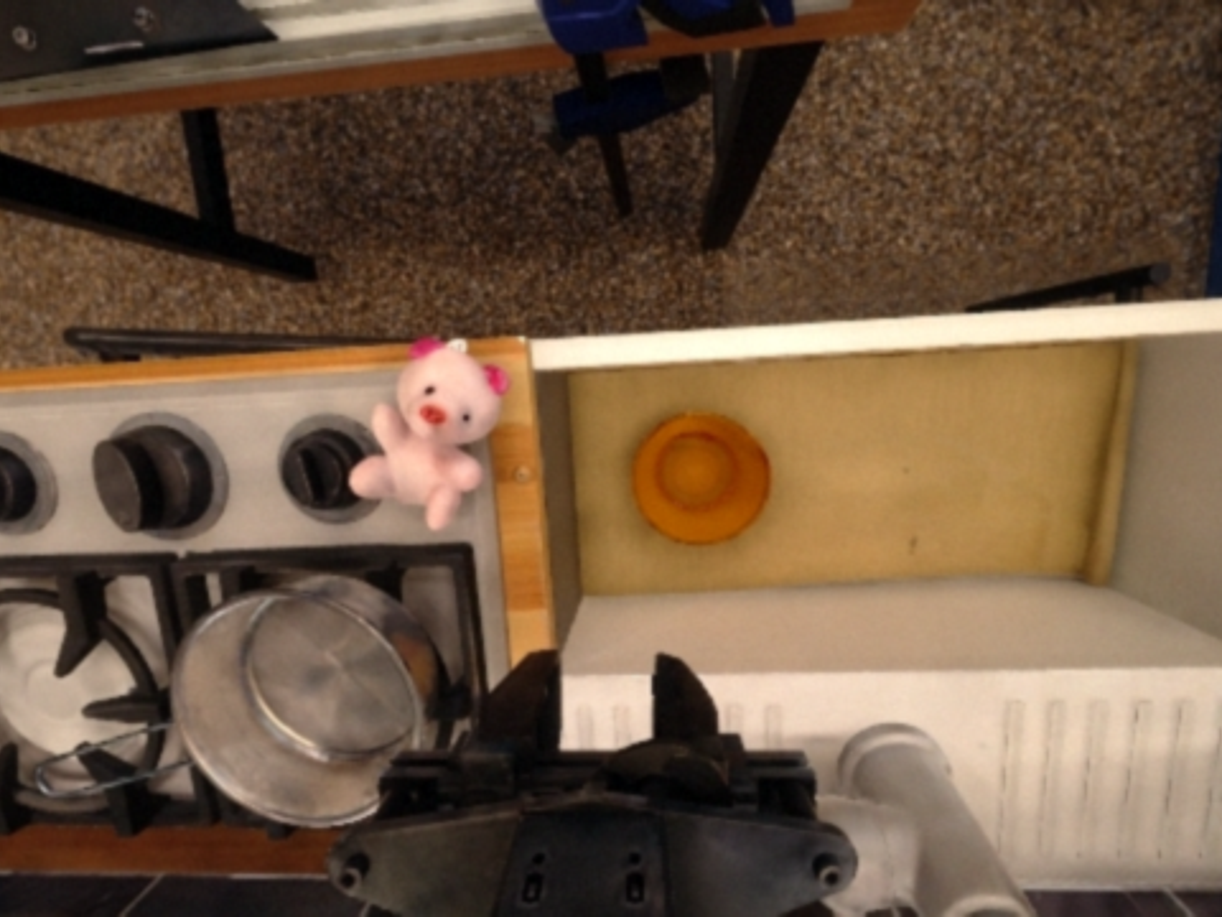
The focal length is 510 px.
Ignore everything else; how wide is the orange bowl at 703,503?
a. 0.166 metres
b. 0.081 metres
b. 0.081 metres
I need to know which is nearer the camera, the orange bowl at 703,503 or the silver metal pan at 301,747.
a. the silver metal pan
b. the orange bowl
a. the silver metal pan
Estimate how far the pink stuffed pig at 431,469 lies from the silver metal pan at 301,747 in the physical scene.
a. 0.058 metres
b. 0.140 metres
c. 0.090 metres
b. 0.140 metres
